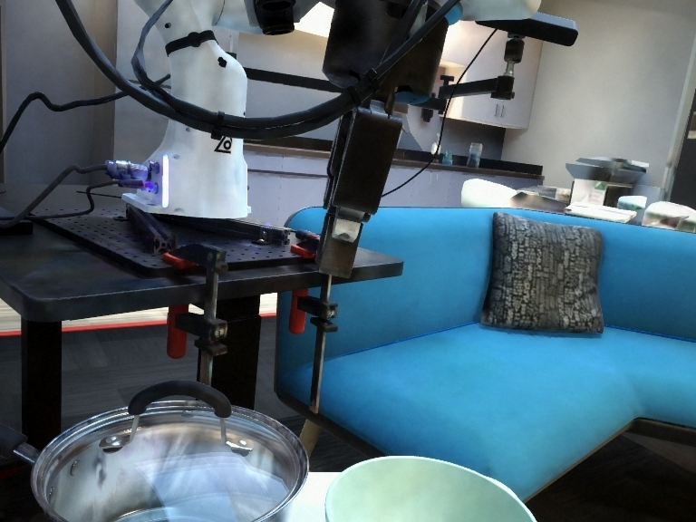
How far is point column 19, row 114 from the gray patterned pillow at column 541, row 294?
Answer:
Straight line: 56.1 inches.
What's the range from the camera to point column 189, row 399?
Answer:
80.1 inches, roughly.
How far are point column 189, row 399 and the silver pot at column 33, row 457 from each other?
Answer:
Just about 67.6 inches.
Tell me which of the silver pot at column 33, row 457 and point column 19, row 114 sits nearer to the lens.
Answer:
Closer: the silver pot at column 33, row 457
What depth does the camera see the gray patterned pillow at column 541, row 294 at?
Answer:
Estimated at 67.3 inches.
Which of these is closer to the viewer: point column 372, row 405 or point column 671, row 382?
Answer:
Point column 372, row 405 sits closer.
